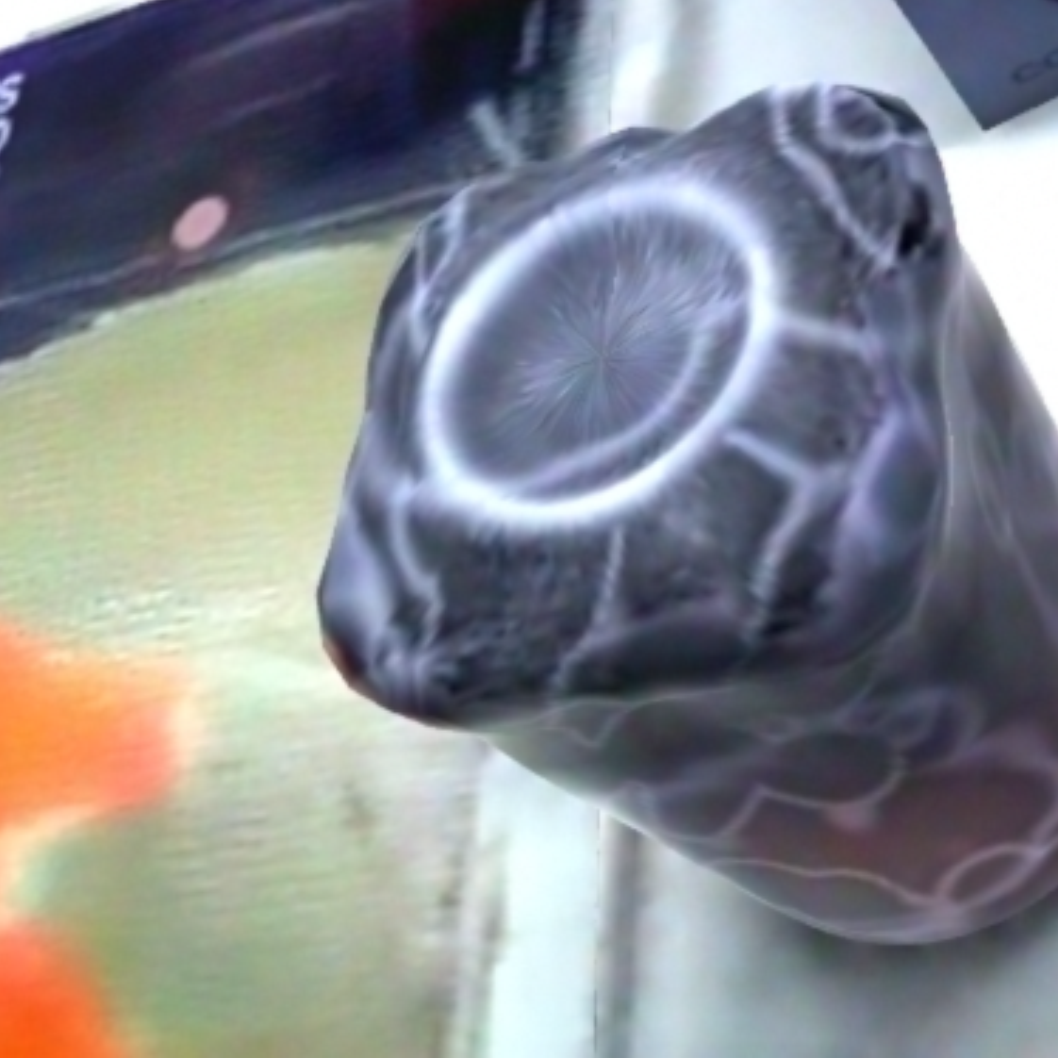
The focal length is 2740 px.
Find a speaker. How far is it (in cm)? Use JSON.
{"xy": [793, 451], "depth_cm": 30.8}
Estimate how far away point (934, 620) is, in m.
0.32
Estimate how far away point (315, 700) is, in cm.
47.2
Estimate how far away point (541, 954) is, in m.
0.42
